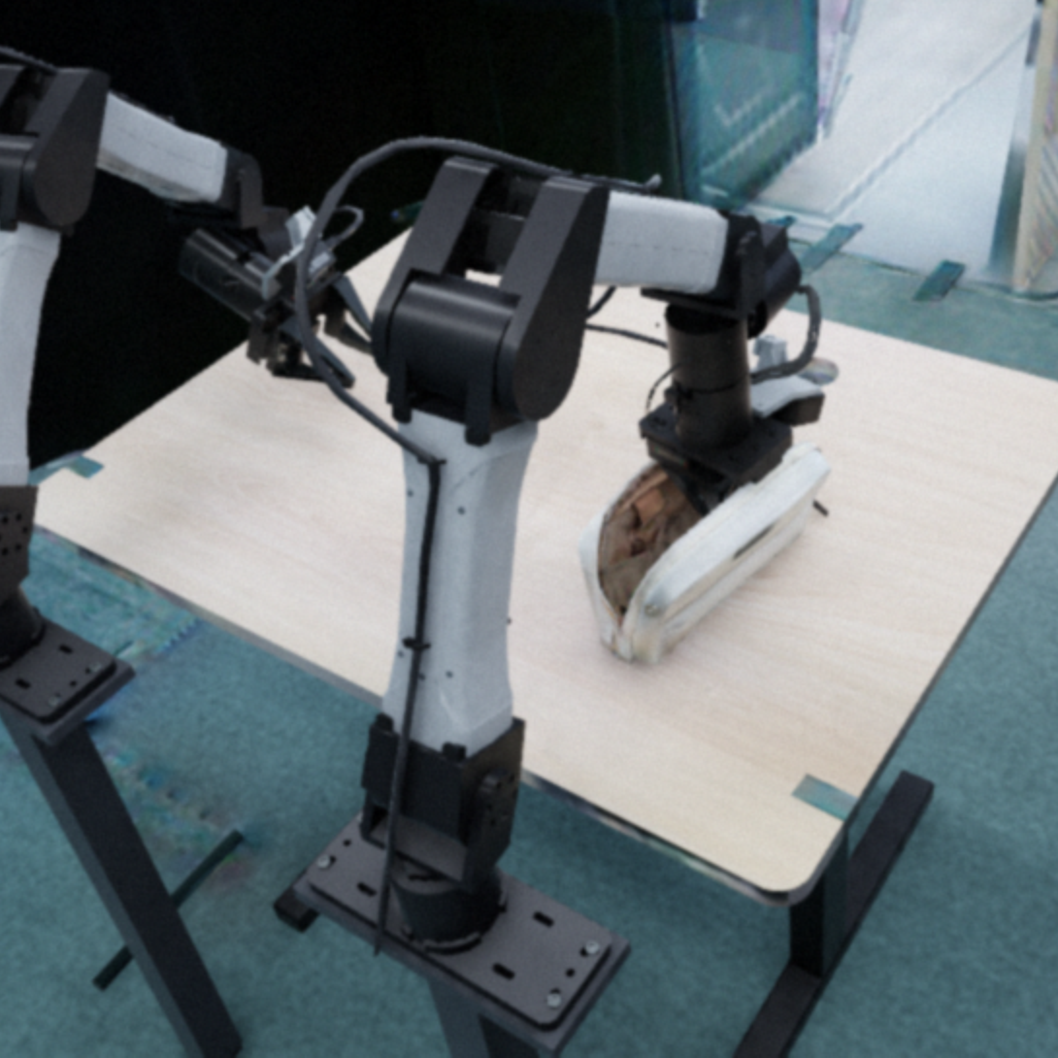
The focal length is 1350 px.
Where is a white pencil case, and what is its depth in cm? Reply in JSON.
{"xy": [680, 562], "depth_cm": 94.4}
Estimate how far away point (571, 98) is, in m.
2.476
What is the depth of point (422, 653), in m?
0.738
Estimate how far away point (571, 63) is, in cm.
243.0
